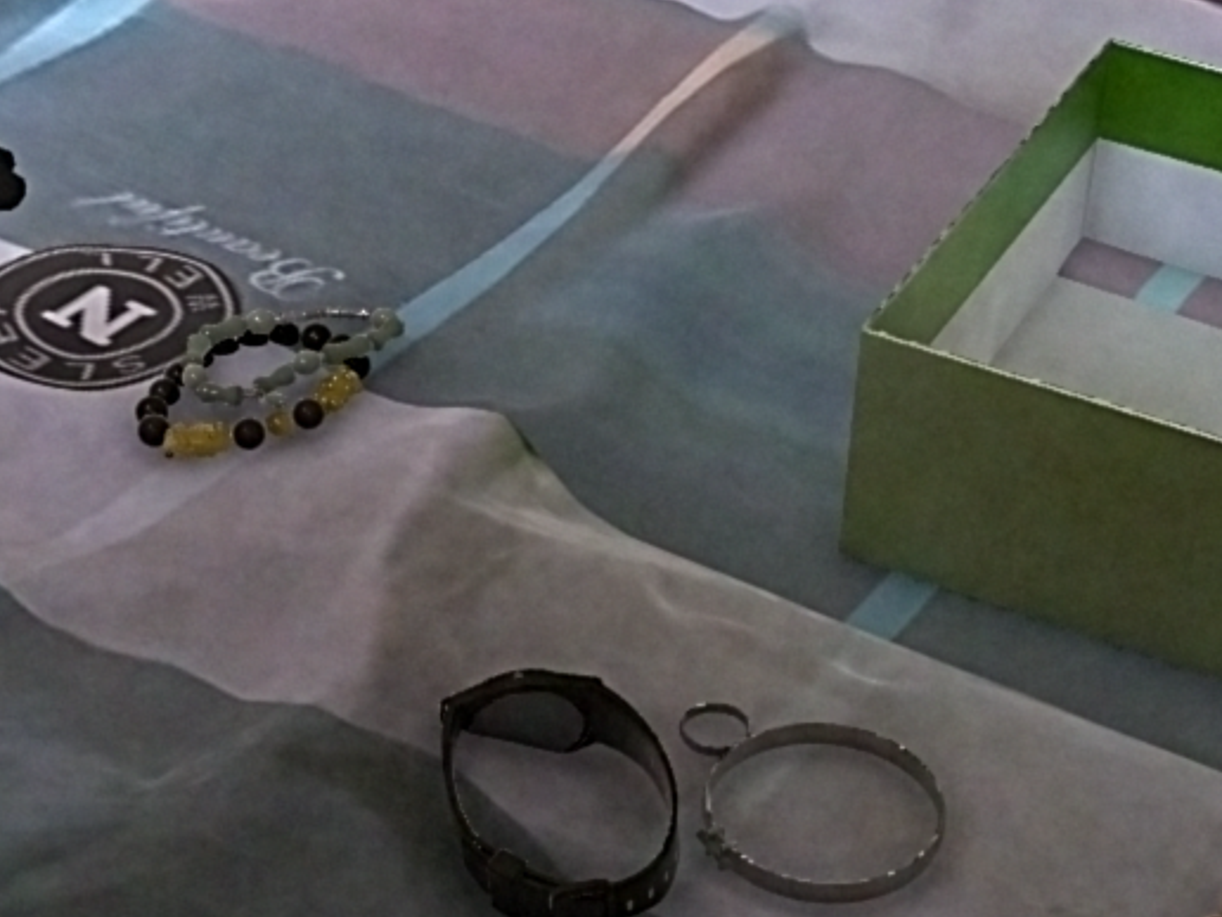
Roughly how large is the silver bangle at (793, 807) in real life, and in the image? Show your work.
Physical span ~ 6.0 cm
Endpoints: (703, 793), (944, 833)
Apparent span = sqrt((944 - 703)**2 + (833 - 793)**2) = 244 px
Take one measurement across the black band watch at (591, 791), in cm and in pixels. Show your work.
Physical span ~ 5.3 cm
Endpoints: (452, 822), (674, 773)
Apparent span = sqrt((674 - 452)**2 + (822 - 773)**2) = 227 px
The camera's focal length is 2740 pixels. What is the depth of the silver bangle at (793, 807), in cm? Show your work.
Distance = focal length * physical span / apparent span = 2740 * 6.0 / 244 = 67.4 cm
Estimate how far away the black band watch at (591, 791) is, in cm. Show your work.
Distance = focal length * physical span / apparent span = 2740 * 5.3 / 227 = 64.0 cm
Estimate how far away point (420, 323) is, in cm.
83.3
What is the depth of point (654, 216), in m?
0.88
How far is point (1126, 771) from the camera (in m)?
0.69
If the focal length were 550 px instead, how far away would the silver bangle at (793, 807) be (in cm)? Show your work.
Distance = focal length * physical span / apparent span = 550 * 6.0 / 244 = 13.5 cm
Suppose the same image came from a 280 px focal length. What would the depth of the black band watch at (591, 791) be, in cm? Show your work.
Distance = focal length * physical span / apparent span = 280 * 5.3 / 227 = 6.5 cm
